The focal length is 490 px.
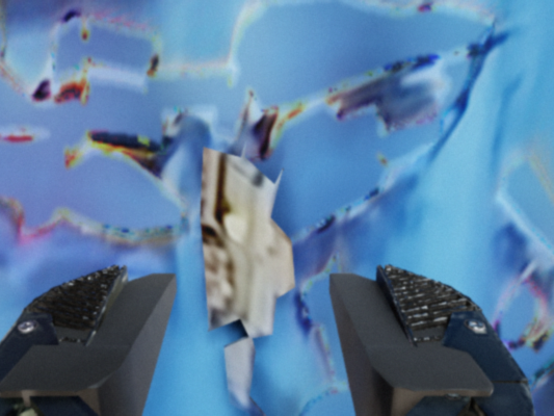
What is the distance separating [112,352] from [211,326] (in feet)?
0.29

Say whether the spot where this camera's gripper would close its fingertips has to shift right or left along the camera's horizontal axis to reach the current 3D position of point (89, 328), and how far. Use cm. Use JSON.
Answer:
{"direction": "left", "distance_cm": 4.3}

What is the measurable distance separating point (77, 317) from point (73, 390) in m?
0.04

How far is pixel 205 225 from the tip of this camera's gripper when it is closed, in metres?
0.03

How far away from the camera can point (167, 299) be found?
6.97 inches

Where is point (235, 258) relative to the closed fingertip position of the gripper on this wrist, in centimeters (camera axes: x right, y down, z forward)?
(-0.8, -0.5, 0.8)

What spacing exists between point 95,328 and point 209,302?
3.09 inches

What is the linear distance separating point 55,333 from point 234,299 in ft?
0.29

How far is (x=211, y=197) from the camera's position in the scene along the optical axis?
21.4cm

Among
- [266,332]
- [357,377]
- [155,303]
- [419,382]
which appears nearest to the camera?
[419,382]

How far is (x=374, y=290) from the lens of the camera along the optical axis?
0.17 meters

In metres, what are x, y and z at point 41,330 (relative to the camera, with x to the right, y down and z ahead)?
(-0.066, 0.034, 0.135)

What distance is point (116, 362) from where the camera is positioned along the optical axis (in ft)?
0.39

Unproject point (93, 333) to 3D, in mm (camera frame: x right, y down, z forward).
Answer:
(-51, 35, 134)

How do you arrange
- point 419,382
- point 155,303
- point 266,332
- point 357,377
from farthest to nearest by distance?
1. point 266,332
2. point 155,303
3. point 357,377
4. point 419,382

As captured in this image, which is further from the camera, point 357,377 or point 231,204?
point 231,204

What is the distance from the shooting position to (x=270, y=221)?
0.699ft

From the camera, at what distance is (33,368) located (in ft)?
0.38

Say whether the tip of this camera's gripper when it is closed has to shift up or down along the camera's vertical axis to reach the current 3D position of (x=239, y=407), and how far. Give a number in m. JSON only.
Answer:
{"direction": "down", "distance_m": 0.060}

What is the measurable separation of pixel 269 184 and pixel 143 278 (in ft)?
0.22

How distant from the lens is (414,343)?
13.1 centimetres

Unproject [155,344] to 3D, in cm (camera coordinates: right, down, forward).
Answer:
(-3.9, 4.4, 15.6)

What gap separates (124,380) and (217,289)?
91 mm

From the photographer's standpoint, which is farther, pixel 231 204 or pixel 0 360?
pixel 231 204

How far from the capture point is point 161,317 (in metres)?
0.17

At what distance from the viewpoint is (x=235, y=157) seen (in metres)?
0.22
